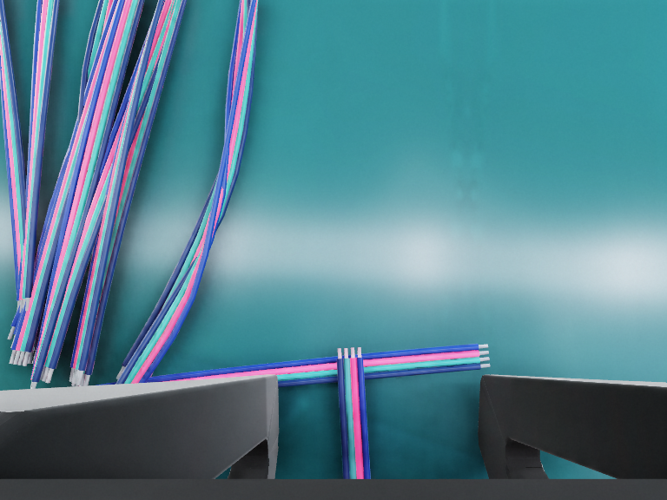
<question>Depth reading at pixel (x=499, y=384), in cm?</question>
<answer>Pixel (x=499, y=384) appears at a camera distance of 8.3 cm.</answer>
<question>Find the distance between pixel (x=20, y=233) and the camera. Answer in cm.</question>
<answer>Judging by eye, pixel (x=20, y=233) is 10.3 cm from the camera.</answer>
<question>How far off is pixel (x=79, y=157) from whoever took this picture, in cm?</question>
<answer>From the lens, pixel (x=79, y=157) is about 10.1 cm away.</answer>
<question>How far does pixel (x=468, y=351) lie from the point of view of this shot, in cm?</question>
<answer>The camera sees pixel (x=468, y=351) at a depth of 9.9 cm.</answer>
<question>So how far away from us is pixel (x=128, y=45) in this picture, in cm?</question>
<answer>The distance between the lens and pixel (x=128, y=45) is 11.1 cm.</answer>
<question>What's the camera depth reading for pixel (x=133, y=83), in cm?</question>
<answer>The distance from the camera to pixel (x=133, y=83) is 10.6 cm.</answer>
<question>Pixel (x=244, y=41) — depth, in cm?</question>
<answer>Measured from the camera, pixel (x=244, y=41) is 11.1 cm away.</answer>
